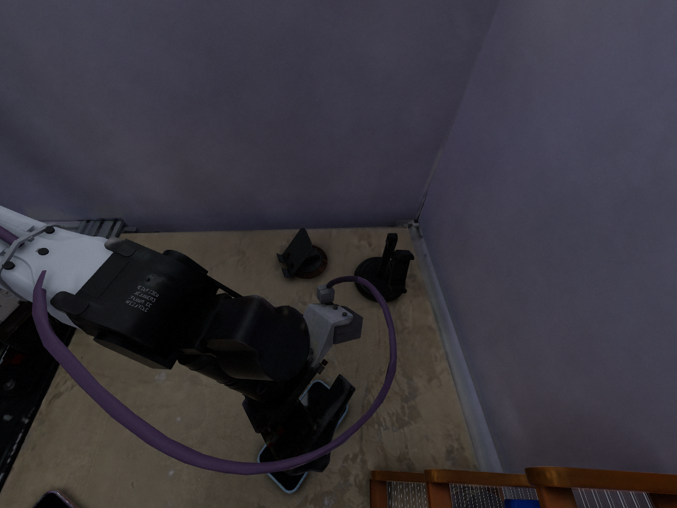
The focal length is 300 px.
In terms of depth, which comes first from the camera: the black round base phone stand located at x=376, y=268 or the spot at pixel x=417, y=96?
the spot at pixel x=417, y=96
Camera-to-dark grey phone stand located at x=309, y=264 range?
around 0.668 m
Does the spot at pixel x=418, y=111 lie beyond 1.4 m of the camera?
nope
